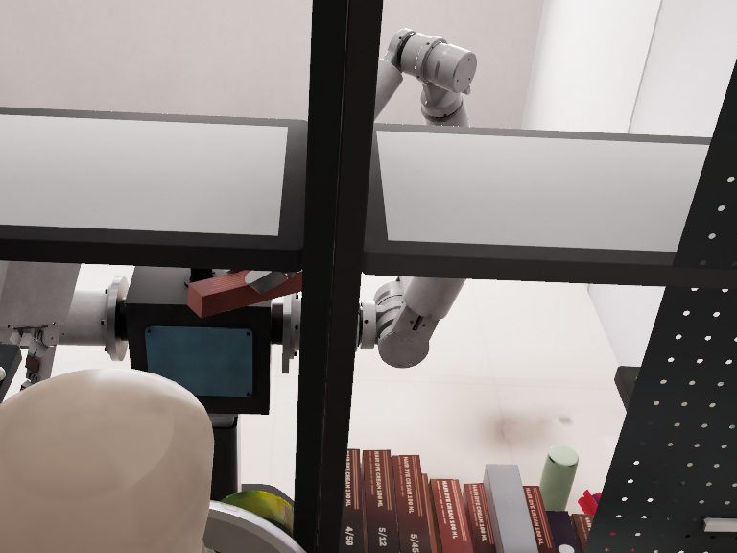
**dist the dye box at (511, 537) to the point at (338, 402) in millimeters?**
approx. 407 mm

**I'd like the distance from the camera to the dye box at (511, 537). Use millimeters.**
approx. 1194 mm

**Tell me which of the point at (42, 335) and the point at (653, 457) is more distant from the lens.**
the point at (42, 335)

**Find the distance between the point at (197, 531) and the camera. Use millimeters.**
approx. 716 mm

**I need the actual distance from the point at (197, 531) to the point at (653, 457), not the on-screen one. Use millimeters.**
approx. 527 mm

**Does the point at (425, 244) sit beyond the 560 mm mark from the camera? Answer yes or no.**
yes

